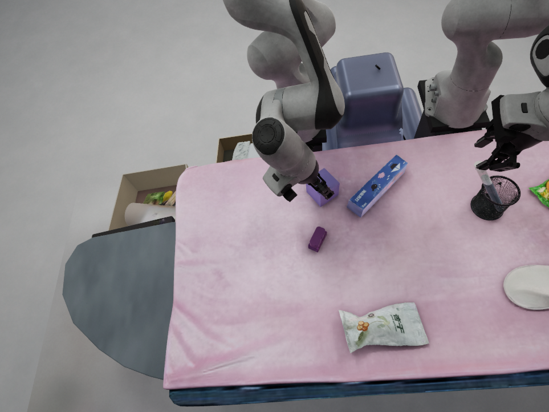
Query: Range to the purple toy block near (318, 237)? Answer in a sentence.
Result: The purple toy block near (318, 237) sits 1003 mm from the camera.
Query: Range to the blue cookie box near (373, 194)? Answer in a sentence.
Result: The blue cookie box near (373, 194) sits 1028 mm from the camera.
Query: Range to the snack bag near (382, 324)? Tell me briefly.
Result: The snack bag near (382, 324) sits 869 mm from the camera.
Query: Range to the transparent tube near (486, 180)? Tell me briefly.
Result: The transparent tube near (486, 180) sits 921 mm from the camera.
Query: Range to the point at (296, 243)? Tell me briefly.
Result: The point at (296, 243) sits 1042 mm from the camera.
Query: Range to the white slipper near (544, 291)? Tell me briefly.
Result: The white slipper near (544, 291) sits 879 mm from the camera.
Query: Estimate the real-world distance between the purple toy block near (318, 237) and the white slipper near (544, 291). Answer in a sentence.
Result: The white slipper near (544, 291) lies at a distance from the purple toy block near (318, 237) of about 552 mm.
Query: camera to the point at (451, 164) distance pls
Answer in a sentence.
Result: Seen from the camera, the point at (451, 164) lies at a depth of 1103 mm.
